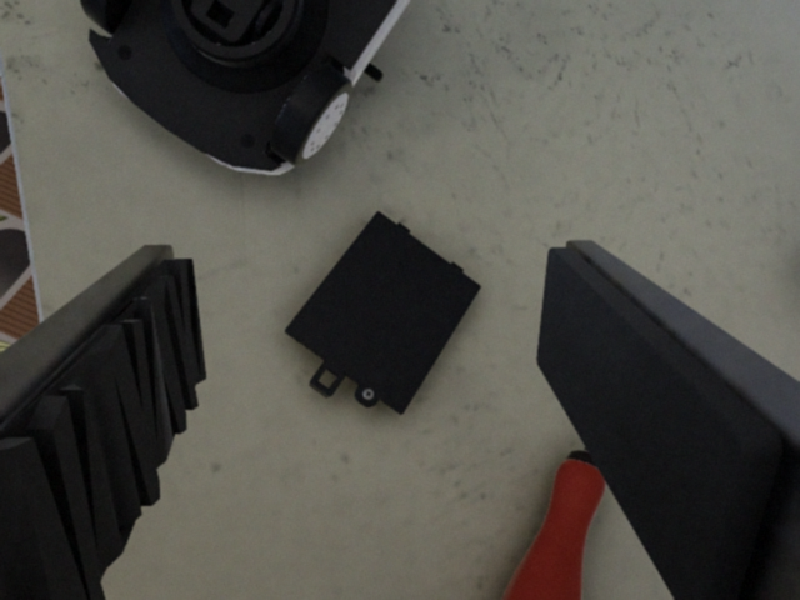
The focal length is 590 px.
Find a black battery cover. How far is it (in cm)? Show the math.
Pixel: (404, 300)
Endpoints: (323, 281), (434, 363)
Size in pixels = sqrt((434 - 323)^2 + (363 - 281)^2) = 138 px
Physical size: about 4.4 cm
Distance from the camera = focal length * physical size / size in pixels = 590 * 4.4 / 138 = 18.8 cm
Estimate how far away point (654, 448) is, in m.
0.055
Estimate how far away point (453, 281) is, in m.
0.203
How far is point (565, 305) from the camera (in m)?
0.079
